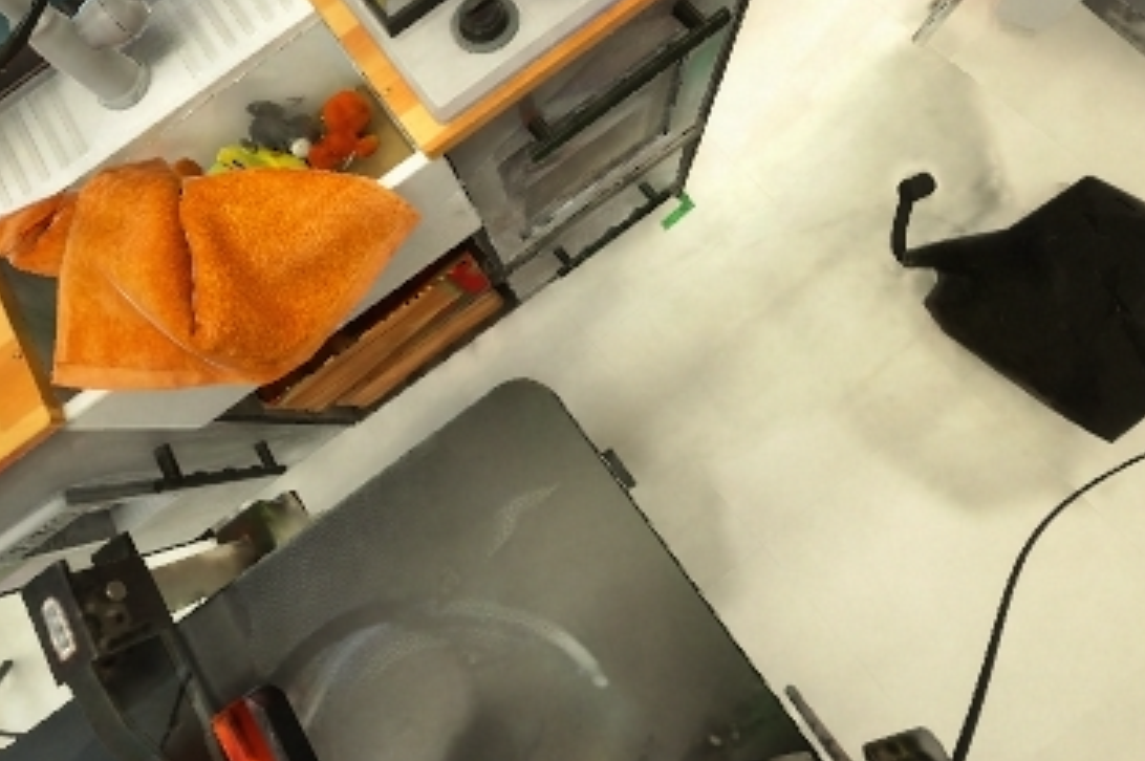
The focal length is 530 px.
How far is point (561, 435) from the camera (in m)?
0.19
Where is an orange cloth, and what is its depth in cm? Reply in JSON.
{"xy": [218, 300], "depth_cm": 35.3}
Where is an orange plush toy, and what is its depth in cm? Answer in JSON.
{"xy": [341, 124], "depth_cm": 46.3}
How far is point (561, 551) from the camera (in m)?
0.19
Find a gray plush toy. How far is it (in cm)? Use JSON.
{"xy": [272, 130], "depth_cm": 46.0}
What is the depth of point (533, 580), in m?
0.18
